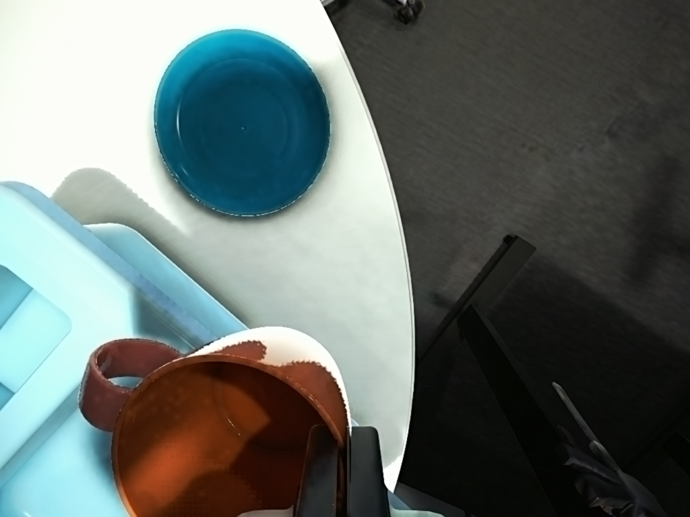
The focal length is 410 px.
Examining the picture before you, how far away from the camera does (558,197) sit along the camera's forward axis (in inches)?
50.17

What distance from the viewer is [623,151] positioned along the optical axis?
1228mm

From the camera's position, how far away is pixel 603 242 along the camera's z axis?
1308mm

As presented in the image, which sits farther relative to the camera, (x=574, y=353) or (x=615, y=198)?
(x=574, y=353)

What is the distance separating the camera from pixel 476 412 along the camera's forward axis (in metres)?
1.50

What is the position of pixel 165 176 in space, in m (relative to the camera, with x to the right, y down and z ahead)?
(-0.109, -0.050, 0.248)

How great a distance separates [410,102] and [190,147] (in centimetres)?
109.1

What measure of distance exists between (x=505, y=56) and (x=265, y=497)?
1.32 m

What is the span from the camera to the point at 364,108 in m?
0.23

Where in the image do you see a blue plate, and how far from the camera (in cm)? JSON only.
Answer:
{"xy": [240, 95], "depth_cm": 23.0}

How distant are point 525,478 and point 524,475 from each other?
0.043ft

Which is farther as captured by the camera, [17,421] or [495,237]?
[495,237]

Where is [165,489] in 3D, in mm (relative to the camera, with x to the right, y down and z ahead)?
(-48, 62, 110)

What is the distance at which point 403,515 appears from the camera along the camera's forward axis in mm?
70

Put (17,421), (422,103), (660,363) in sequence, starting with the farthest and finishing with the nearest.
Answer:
(660,363) > (422,103) > (17,421)

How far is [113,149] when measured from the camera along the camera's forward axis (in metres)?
0.24

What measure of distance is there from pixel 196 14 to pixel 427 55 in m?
1.10

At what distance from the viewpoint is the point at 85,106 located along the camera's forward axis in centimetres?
23.9
